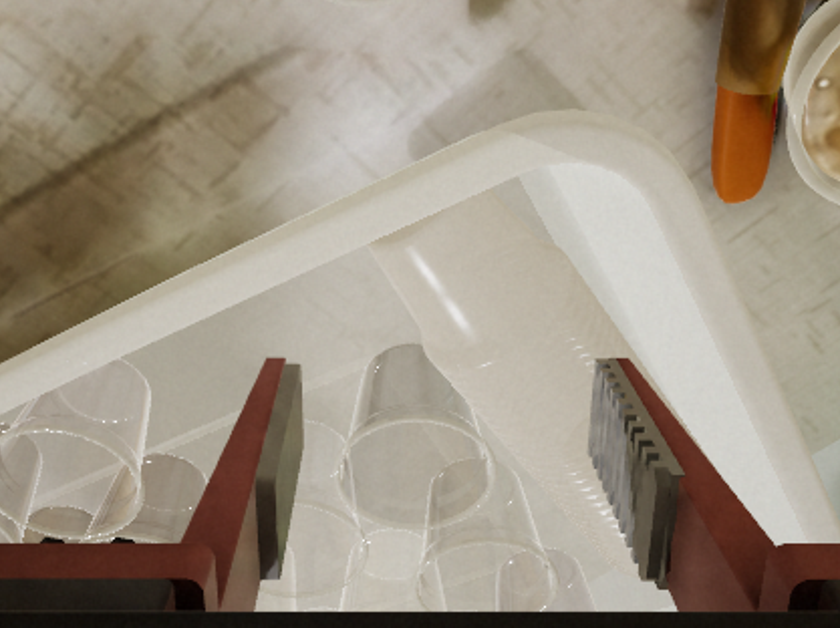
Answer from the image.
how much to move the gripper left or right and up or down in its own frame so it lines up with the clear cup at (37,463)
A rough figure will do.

0.12 m to the left and 0.06 m down

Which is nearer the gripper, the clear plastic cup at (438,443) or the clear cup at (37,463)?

the clear plastic cup

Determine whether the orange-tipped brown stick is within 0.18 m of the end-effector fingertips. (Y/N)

Y

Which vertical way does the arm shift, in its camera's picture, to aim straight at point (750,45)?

up

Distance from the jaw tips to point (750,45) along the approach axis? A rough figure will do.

0.05 m

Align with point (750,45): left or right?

right

